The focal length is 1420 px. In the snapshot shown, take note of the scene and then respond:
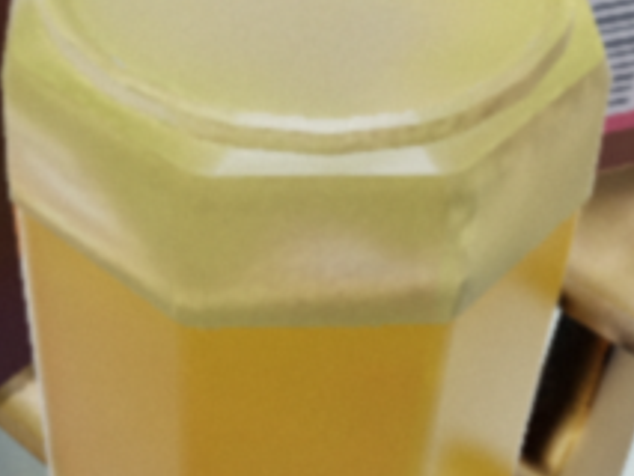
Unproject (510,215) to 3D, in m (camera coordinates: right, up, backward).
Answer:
(0.021, 0.002, -0.152)

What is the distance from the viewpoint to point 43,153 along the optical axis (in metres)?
0.153

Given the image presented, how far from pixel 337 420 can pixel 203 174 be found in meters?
0.040

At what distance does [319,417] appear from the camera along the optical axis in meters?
0.165

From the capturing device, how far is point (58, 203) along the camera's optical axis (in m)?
0.156

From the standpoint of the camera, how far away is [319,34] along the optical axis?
15.2 centimetres

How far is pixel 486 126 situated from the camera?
0.145m

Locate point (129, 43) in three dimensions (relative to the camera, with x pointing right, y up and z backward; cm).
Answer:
(-2.0, 2.0, -14.9)

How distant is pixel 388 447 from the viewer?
17.0cm

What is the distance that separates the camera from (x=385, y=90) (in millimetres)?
146

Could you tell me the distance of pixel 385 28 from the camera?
153 mm

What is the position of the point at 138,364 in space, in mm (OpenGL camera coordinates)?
(-21, -15, -165)

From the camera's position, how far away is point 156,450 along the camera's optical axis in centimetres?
17.3
